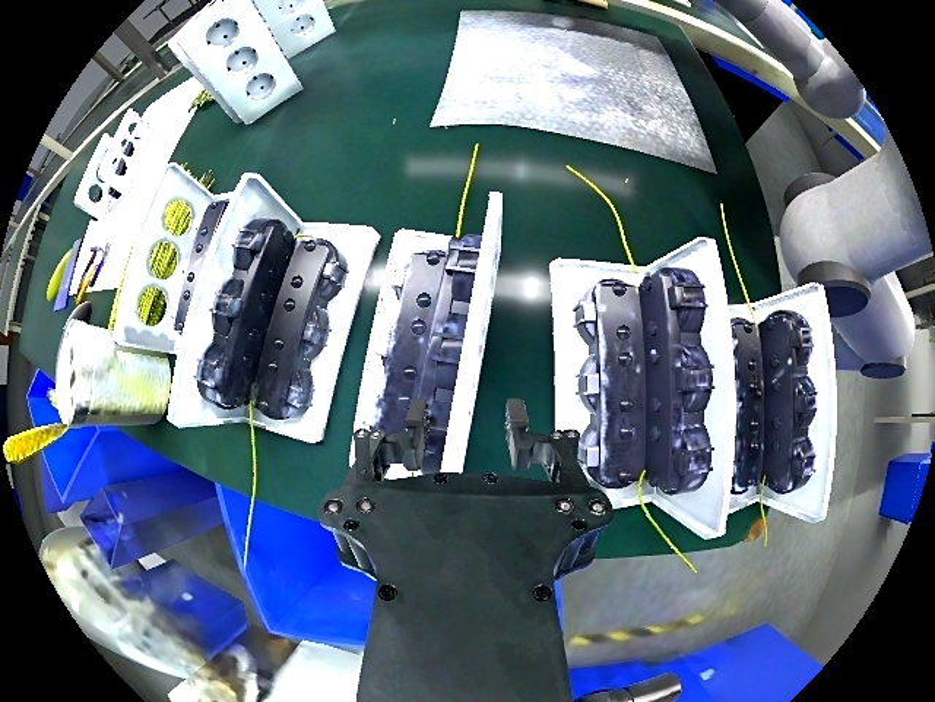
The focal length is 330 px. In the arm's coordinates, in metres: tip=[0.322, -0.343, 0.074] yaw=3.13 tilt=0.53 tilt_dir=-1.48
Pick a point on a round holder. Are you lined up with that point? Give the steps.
Round holder: pixel (100, 366)
Spot straight below the gripper: (473, 409)
Gap right in the picture ~ -0.324 m
Gap up in the picture ~ 0.020 m
Picture right, in the arm's axes = (cos(yaw), sin(yaw)) = (cos(3.13), sin(3.13)) = (-1.000, 0.012)
Picture up, in the arm's axes = (-sin(yaw), cos(yaw)) = (-0.012, -1.000)
Move = gap right * picture right + gap up * picture up = -0.324 * (-1.000, 0.012) + 0.020 * (-0.012, -1.000) = (0.324, -0.024) m
New position = tip + move = (0.322, -0.343) + (0.324, -0.024) = (0.646, -0.367) m
Length of the move = sqrt(0.324**2 + (-0.024)**2) = 0.325 m
Lined up (within 0.02 m)? 0.325 >= 0.02, so no
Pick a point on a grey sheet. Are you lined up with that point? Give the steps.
Grey sheet: pixel (481, 85)
Spot straight below the gripper: (473, 409)
Gap right in the picture ~ 0.011 m
Gap up in the picture ~ 0.323 m
Picture right, in the arm's axes = (cos(yaw), sin(yaw)) = (cos(3.13), sin(3.13)) = (-1.000, 0.012)
Picture up, in the arm's axes = (-sin(yaw), cos(yaw)) = (-0.012, -1.000)
Move = gap right * picture right + gap up * picture up = 0.011 * (-1.000, 0.012) + 0.323 * (-0.012, -1.000) = (-0.015, -0.323) m
New position = tip + move = (0.322, -0.343) + (-0.015, -0.323) = (0.307, -0.666) m
Length of the move = sqrt((-0.015)**2 + (-0.323)**2) = 0.323 m
Lined up (within 0.02 m)? 0.323 >= 0.02, so no
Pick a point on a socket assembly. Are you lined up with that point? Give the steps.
Socket assembly: pixel (180, 187)
Spot straight below the gripper: (473, 409)
Gap right in the picture ~ -0.300 m
Gap up in the picture ~ 0.210 m
Picture right, in the arm's axes = (cos(yaw), sin(yaw)) = (cos(3.13), sin(3.13)) = (-1.000, 0.012)
Picture up, in the arm's axes = (-sin(yaw), cos(yaw)) = (-0.012, -1.000)
Move = gap right * picture right + gap up * picture up = -0.300 * (-1.000, 0.012) + 0.210 * (-0.012, -1.000) = (0.297, -0.214) m
New position = tip + move = (0.322, -0.343) + (0.297, -0.214) = (0.619, -0.557) m
Length of the move = sqrt(0.297**2 + (-0.214)**2) = 0.366 m
Lined up (within 0.02 m)? 0.366 >= 0.02, so no
